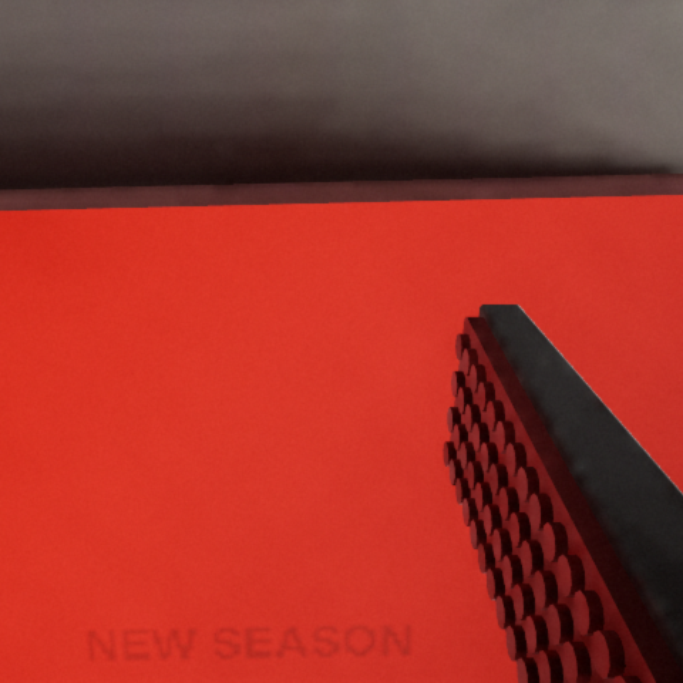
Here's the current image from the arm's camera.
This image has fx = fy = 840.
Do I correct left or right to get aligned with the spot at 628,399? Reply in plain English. I'd say right.
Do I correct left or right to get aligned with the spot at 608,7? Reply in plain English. I'd say right.
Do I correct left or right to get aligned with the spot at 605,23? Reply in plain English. I'd say right.
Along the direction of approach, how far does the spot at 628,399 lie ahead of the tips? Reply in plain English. That'd be 5.7 centimeters.
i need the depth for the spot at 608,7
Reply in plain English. Approximately 26.3 centimeters.
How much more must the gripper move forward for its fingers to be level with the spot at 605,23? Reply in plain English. Looks like 18.6 centimeters.
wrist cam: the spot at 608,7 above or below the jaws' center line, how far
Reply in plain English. Move 2.8 centimeters up.
